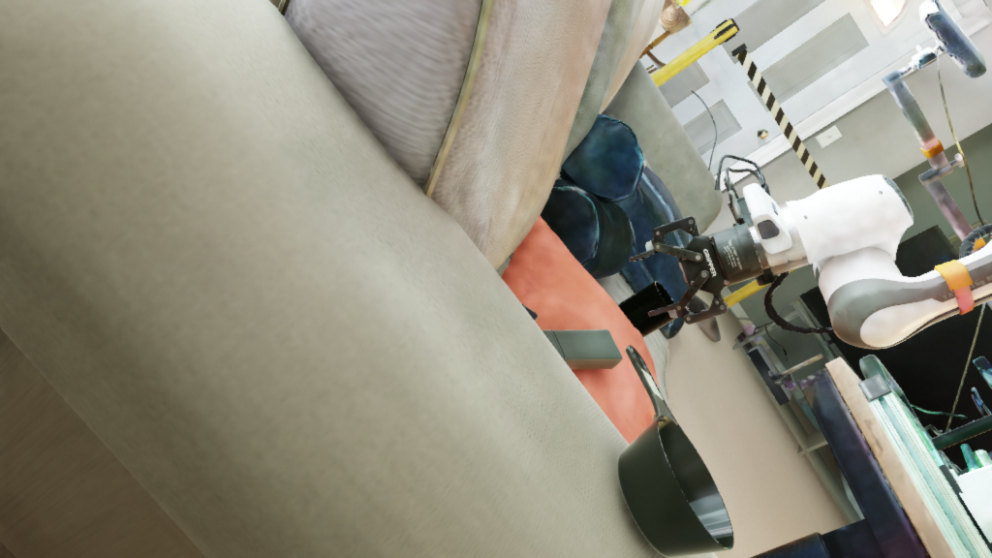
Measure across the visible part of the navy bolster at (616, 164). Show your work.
Real size ~ 13.5 cm
Endpoints: (580, 143), (641, 179)
Apparent size = sqrt((641 - 580)**2 + (179 - 143)**2) = 71 px
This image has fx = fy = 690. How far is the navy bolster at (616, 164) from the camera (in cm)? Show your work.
Distance = focal length * real size / apparent size = 690 * 13.5 / 71 = 131.2 cm
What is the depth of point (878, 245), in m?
0.89
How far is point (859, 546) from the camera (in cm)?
106.6
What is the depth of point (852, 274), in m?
0.87
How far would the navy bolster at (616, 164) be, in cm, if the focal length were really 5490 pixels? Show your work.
Distance = focal length * real size / apparent size = 5490 * 13.5 / 71 = 1043.9 cm
